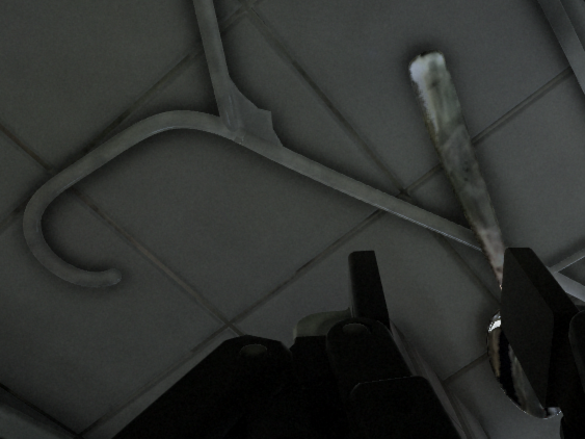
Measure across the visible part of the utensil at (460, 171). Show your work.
Physical span ≈ 1.6 cm
Opposite edges: (446, 176), (479, 165)
Apparent span = √((479 - 446)² + (176 - 165)²) = 35 px
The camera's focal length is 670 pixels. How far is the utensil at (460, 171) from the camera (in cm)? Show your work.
Depth = focal length · physical span / apparent span = 670 · 1.6 / 35 = 30.6 cm
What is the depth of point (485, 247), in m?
0.315
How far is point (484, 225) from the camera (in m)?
0.312
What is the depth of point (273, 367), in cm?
11.0
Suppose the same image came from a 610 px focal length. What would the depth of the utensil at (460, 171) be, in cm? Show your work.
Depth = focal length · physical span / apparent span = 610 · 1.6 / 35 = 27.9 cm
